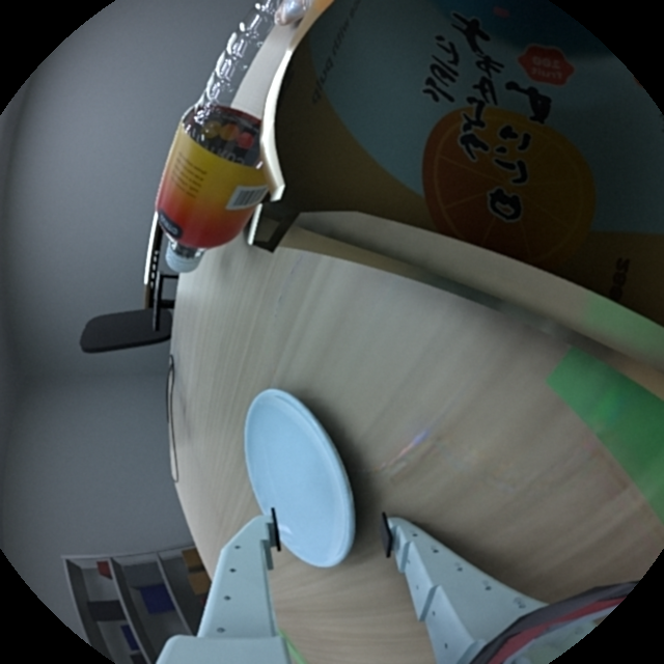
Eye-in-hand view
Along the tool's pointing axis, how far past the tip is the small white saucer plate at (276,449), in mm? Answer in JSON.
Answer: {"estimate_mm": 53}
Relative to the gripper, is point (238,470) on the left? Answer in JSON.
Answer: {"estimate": true}
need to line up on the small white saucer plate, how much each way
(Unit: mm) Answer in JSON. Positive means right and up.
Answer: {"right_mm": -31, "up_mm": 7}
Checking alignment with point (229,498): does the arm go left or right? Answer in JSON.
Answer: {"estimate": "left"}
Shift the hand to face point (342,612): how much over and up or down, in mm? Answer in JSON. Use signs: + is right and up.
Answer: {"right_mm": 4, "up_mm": -91}
